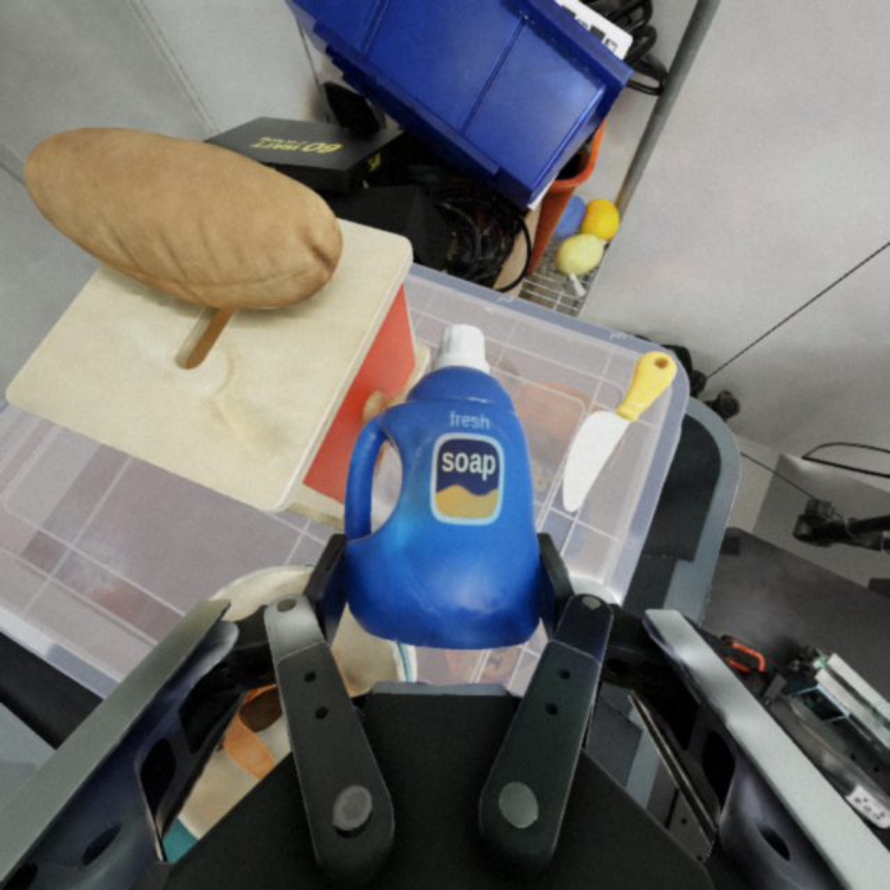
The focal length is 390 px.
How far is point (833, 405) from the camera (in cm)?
100.5
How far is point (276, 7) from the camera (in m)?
0.720
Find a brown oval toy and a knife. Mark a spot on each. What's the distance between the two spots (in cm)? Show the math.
Brown oval toy: at (224, 230), depth ≈ 13.5 cm
Knife: at (607, 427), depth ≈ 26.8 cm
Gap across the image ≈ 19.9 cm
Depth gap = 26.8 - 13.5 = 13.3 cm
Total distance = sqrt(gap across the image^2 + depth gap^2) = sqrt(19.9^2 + 13.3^2) = 23.9 cm
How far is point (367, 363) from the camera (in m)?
0.201
